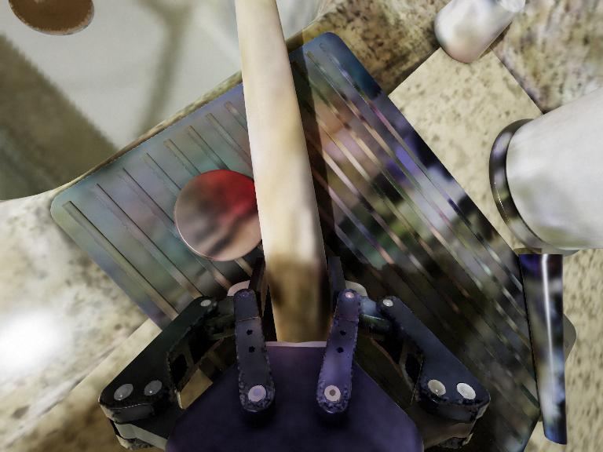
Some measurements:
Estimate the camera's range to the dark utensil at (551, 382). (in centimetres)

The depth is 24.2 centimetres.

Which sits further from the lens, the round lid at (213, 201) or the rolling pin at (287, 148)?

Probably the round lid.

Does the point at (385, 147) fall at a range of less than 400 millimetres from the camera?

yes

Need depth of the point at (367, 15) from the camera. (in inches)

It's about 11.3 inches away.

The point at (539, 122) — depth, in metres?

About 0.279 metres from the camera.

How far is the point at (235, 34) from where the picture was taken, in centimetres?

I'd estimate 46.8 centimetres.

